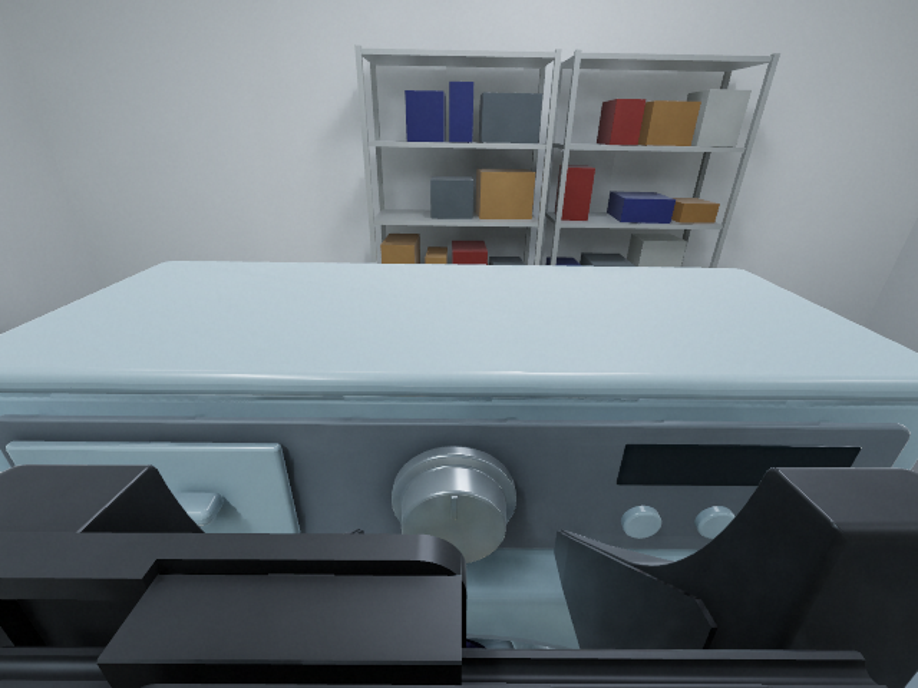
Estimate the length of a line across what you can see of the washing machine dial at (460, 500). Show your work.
Actual size ≈ 4.4 cm
Endpoints: (398, 473), (507, 521)
Size in pixels = √((507 − 398)² + (521 − 473)²) = 119 px
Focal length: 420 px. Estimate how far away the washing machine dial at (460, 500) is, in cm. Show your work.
Depth = focal length × actual size / size in pixels = 420 × 4.4 / 119 = 15.5 cm
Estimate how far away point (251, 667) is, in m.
0.033
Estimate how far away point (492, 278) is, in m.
0.246
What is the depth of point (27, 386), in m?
0.148
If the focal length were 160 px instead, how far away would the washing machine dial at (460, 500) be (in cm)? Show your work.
Depth = focal length × actual size / size in pixels = 160 × 4.4 / 119 = 5.9 cm
